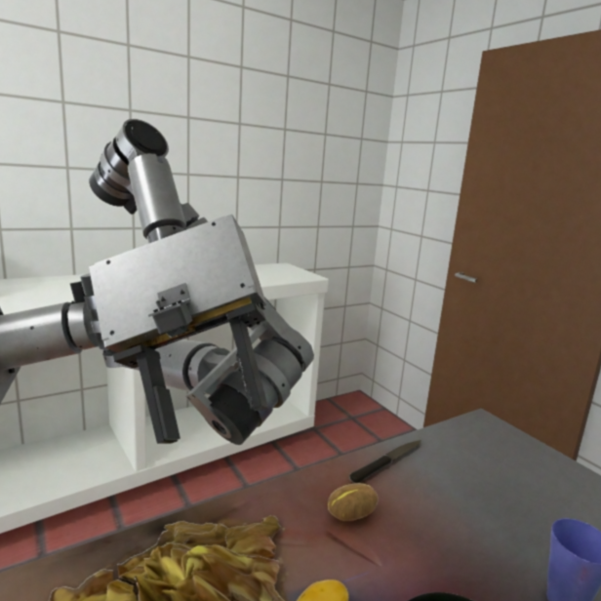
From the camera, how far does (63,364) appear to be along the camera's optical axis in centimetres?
212.3

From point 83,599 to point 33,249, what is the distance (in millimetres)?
1637

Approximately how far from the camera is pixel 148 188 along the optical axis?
0.454 metres

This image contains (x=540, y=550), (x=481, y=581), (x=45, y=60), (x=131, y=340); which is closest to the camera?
(x=131, y=340)

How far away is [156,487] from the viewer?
2.138 meters

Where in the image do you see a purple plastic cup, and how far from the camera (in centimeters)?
(575,580), 62.7 centimeters

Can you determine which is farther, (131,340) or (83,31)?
(83,31)

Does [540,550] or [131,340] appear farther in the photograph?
[540,550]

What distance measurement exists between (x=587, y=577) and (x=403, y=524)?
0.285m

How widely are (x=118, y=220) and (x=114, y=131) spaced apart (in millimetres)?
377

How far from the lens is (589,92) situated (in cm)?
169.8

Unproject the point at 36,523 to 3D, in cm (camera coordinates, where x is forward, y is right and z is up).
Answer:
(190.1, -105.4, -89.0)

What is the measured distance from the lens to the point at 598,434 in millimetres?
1836

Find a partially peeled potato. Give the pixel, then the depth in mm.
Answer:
(364,504), 796 mm

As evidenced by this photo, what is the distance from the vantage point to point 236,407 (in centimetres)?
47.0

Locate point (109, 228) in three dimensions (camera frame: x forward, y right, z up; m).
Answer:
(2.058, -0.838, 0.316)

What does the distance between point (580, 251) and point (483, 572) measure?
147.8 centimetres

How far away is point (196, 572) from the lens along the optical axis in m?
0.602

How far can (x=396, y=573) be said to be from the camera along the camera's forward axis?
2.339 feet
